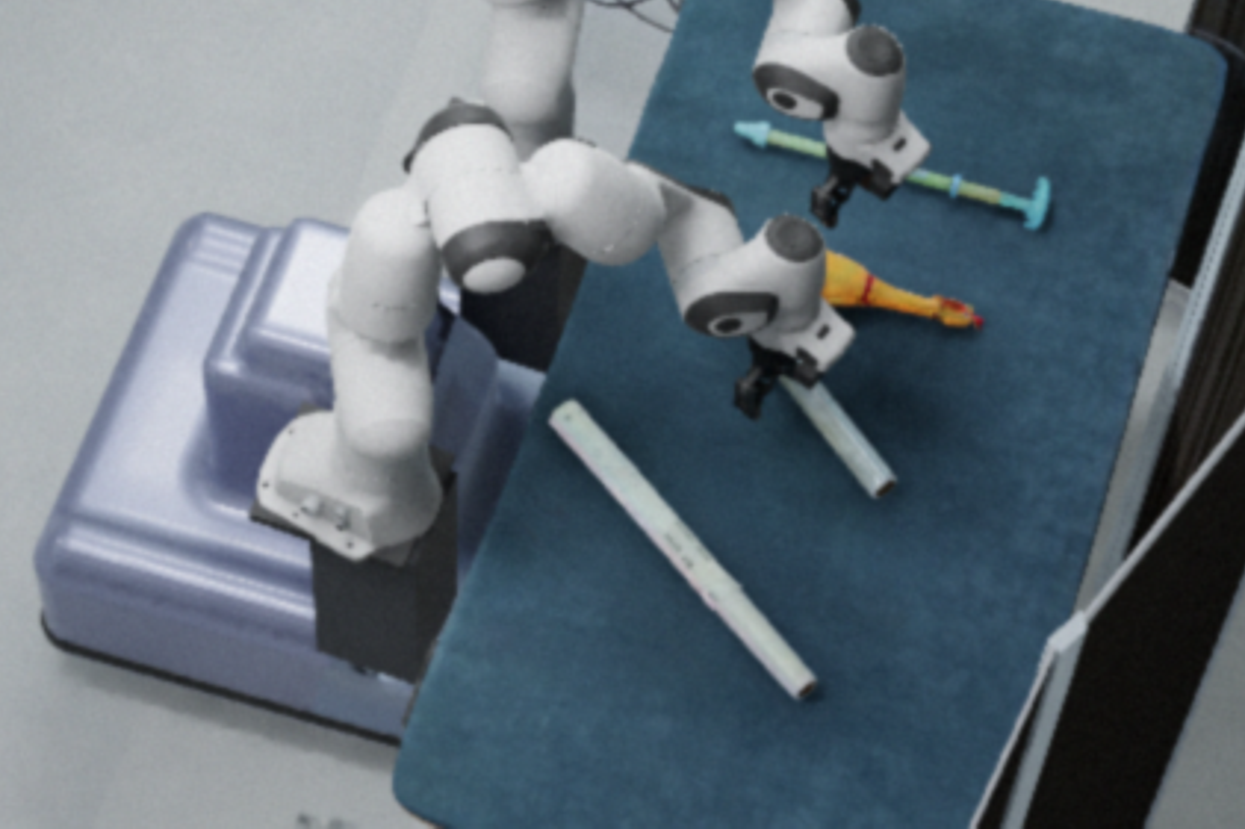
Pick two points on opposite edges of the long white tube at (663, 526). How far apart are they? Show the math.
True span ≈ 48.6 cm
Edges: (559, 407), (809, 693)
Span in the image = √((809 - 559)² + (693 - 407)²) = 380 px
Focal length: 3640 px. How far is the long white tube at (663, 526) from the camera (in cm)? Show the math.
Depth = focal length · true span / span in the image = 3640 · 48.6 / 380 = 465.5 cm
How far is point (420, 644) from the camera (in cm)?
464.9
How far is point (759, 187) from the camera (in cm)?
477.0
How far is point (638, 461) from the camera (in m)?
4.54
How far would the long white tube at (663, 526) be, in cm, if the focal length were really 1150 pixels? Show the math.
Depth = focal length · true span / span in the image = 1150 · 48.6 / 380 = 147.1 cm
